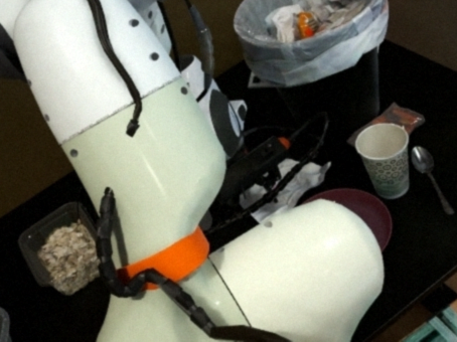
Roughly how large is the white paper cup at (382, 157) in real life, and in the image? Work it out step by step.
True size ≈ 13.2 cm
Endpoints: (382, 122), (382, 196)
Apparent size = 196 − 122 = 74 px
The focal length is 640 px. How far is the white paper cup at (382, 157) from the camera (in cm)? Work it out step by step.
Depth = focal length × true size / apparent size = 640 × 13.2 / 74 = 114.2 cm
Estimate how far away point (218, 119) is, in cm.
88.8
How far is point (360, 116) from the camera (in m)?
1.241
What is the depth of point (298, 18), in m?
1.255
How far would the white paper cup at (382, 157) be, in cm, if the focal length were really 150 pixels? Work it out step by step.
Depth = focal length × true size / apparent size = 150 × 13.2 / 74 = 26.8 cm
